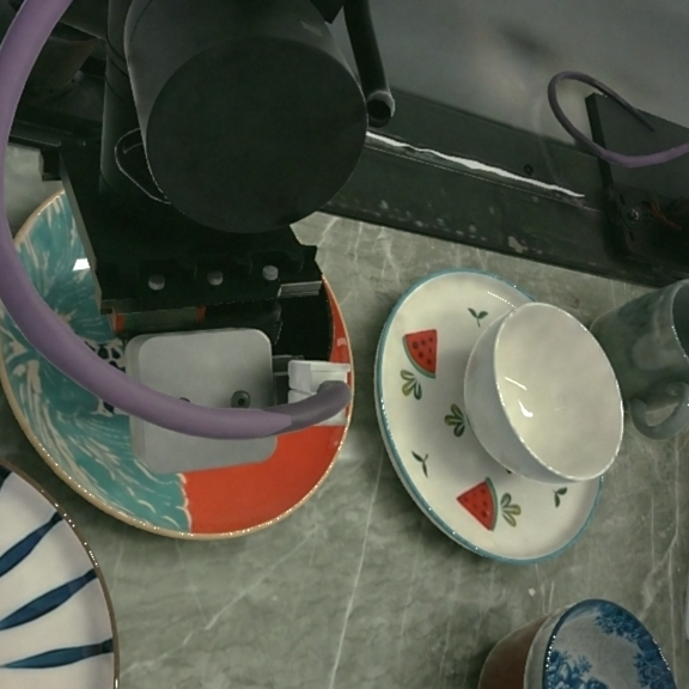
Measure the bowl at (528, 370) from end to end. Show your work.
Physical size ≈ 12.1 cm
Edge pixels: (543, 302), (543, 482)
Size in pixels = 482 − 302 = 180 px
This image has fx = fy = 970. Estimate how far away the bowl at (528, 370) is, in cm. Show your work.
Distance = focal length × physical size ÷ size in pixels = 970 × 12.1 ÷ 180 = 65.2 cm
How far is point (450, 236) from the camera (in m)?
0.727
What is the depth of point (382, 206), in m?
0.695
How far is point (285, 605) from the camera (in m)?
0.544
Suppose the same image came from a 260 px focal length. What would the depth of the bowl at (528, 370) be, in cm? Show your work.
Distance = focal length × physical size ÷ size in pixels = 260 × 12.1 ÷ 180 = 17.5 cm
